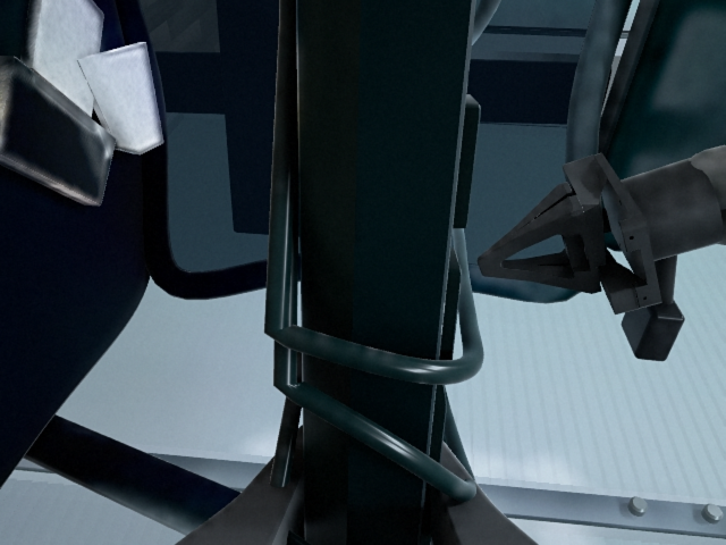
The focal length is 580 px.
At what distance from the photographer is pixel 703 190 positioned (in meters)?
0.340

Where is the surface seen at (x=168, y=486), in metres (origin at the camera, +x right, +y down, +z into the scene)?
(-0.167, 0.183, 0.493)

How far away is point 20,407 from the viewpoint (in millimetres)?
510

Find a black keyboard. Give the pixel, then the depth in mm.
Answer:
(390, 162), 59 mm

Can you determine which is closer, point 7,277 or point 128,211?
point 7,277

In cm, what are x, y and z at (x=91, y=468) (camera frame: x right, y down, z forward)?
(-24.3, 17.5, 51.5)

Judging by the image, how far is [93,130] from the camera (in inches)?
21.96

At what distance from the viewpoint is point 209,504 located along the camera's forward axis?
1.561 ft

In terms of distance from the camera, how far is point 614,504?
2.463 feet

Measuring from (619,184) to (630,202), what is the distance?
0.025 m

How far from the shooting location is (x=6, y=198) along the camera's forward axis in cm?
47.3

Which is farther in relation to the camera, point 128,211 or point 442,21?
point 128,211

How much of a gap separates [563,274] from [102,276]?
486 millimetres

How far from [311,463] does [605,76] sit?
2.225 feet

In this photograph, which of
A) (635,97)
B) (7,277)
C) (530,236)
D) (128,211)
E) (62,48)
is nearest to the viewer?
(530,236)

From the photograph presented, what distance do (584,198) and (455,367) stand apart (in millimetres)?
327

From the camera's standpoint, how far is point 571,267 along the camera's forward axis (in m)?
0.393

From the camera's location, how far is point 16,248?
1.607 feet
